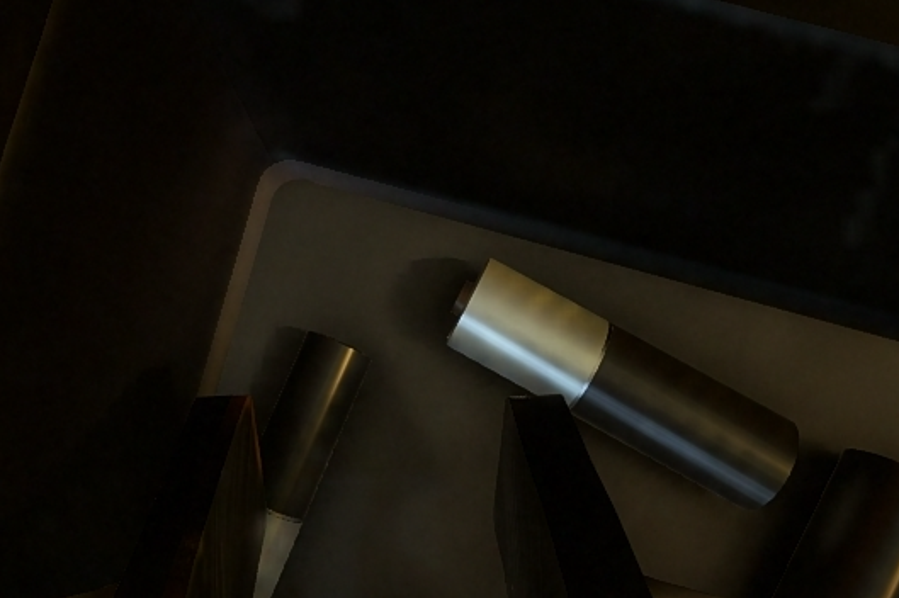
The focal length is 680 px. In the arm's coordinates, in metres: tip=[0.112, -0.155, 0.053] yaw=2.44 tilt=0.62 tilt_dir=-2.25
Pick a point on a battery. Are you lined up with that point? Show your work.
Battery: pixel (680, 430)
Where the gripper would land if lowered vertically: (381, 438)
Gap right in the picture ≈ 0.041 m
Gap up in the picture ≈ 0.003 m
Picture right, in the arm's axes = (cos(yaw), sin(yaw)) = (cos(2.44), sin(2.44)) = (-0.764, 0.645)
Picture up, in the arm's axes = (-sin(yaw), cos(yaw)) = (-0.645, -0.764)
Move = gap right × picture right + gap up × picture up = 0.041 × (-0.764, 0.645) + 0.003 × (-0.645, -0.764) = (-0.033, 0.024) m
Target = tip + move = (0.112, -0.155) + (-0.033, 0.024) = (0.079, -0.131) m
Distance to move = √((-0.033)² + 0.024²) = 0.041 m
Lined up (within 0.02 m)? 0.041 ≥ 0.02, so no
